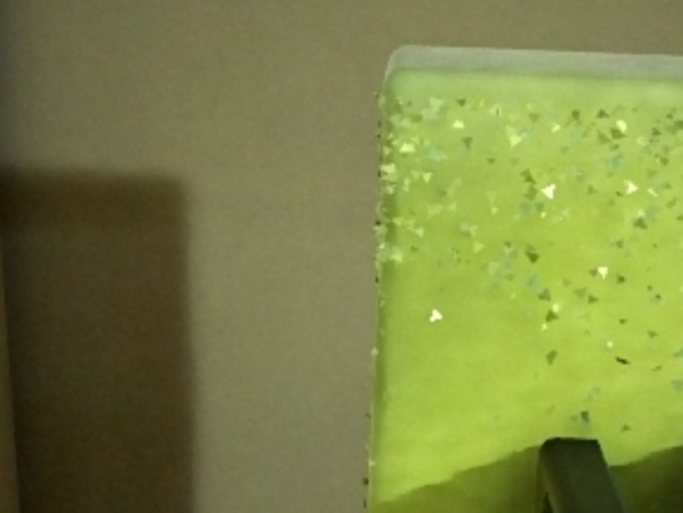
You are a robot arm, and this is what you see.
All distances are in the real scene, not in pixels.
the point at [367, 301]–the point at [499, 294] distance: 167 millimeters
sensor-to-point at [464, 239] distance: 150 millimeters
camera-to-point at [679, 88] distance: 144 millimeters
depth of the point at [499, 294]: 152 millimeters
